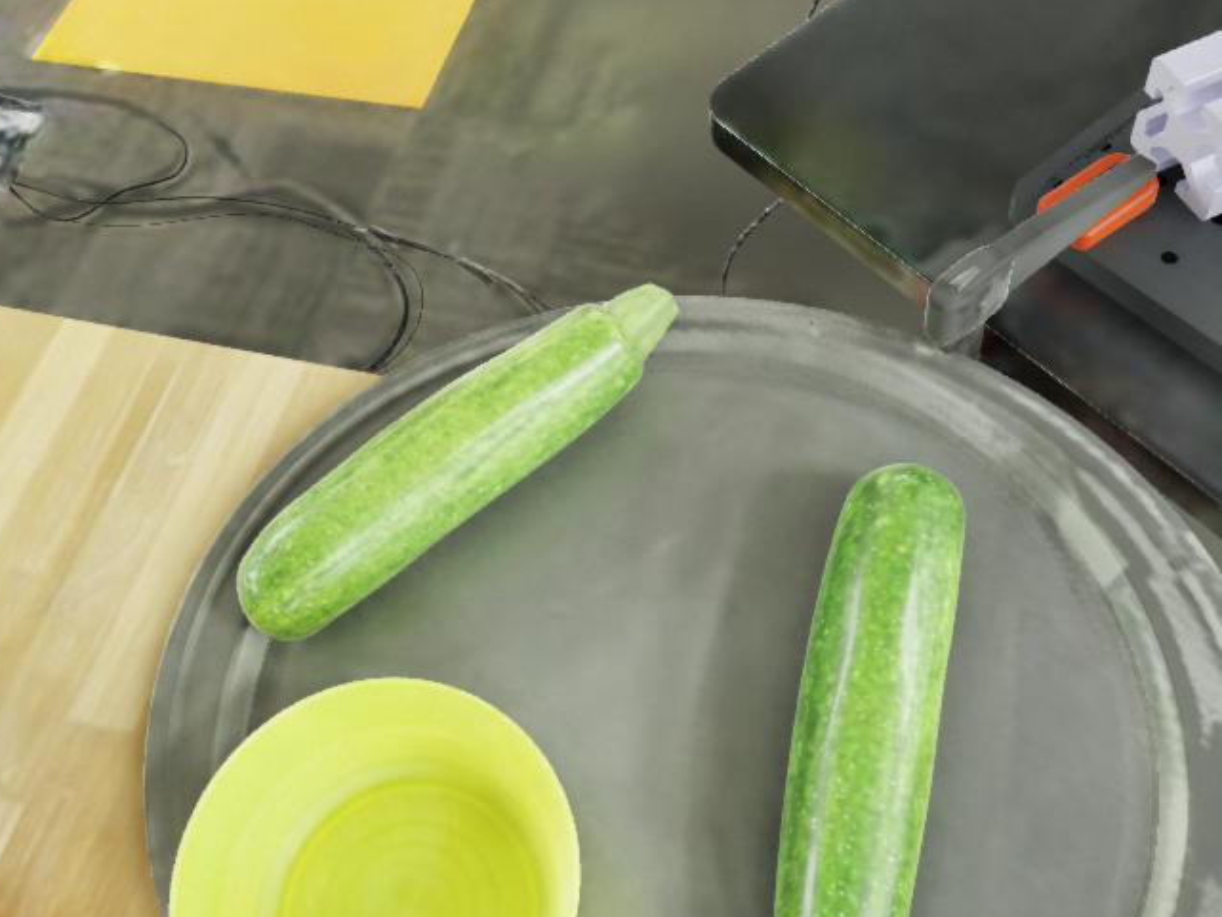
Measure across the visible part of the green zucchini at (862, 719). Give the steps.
Actual size ~ 4.0 cm
Edge pixels: (796, 710), (937, 730)
Size in the image = sqrt((937 - 796)**2 + (730 - 710)**2) = 142 px
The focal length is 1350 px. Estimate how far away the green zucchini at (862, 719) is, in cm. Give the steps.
Depth = focal length * actual size / size in the image = 1350 * 4.0 / 142 = 38.0 cm
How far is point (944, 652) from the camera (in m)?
0.40
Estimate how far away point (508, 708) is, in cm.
45.6
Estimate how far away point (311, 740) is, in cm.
42.8
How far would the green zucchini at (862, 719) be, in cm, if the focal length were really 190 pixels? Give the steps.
Depth = focal length * actual size / size in the image = 190 * 4.0 / 142 = 5.4 cm
